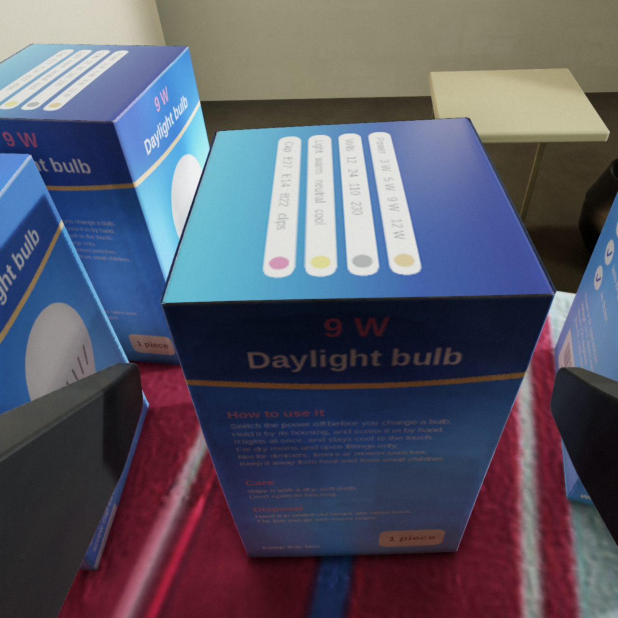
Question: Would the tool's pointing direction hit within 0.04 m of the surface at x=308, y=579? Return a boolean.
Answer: false

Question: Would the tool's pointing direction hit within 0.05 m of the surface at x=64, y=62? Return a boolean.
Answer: false

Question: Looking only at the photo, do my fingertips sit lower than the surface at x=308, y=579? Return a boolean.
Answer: False.

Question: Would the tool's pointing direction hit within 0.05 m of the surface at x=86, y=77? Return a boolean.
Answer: false

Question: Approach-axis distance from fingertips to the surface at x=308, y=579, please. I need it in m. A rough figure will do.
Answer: 0.03 m along the approach axis.

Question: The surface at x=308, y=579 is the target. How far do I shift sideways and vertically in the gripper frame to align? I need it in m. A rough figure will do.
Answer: Move 0.01 m to the left and 0.08 m down.

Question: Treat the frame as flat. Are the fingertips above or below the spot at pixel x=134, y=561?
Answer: In the frame, the fingertips are above the spot at pixel x=134, y=561.

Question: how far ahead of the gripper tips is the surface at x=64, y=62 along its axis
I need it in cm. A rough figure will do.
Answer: About 11 cm.

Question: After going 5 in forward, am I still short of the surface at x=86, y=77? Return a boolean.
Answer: false

